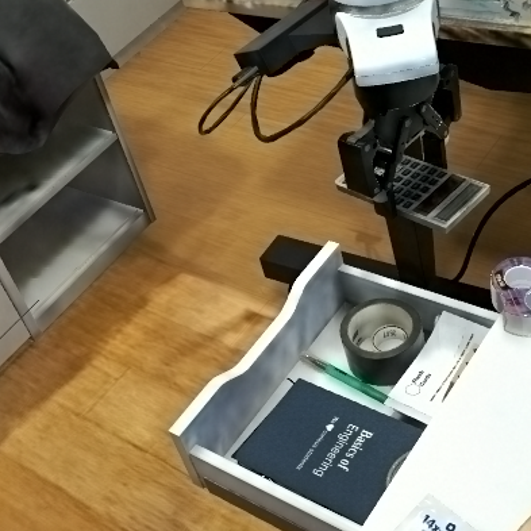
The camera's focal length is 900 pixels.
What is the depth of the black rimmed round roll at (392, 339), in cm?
105.8
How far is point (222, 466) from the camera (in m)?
0.957
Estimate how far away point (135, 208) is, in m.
2.198
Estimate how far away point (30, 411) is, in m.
1.820
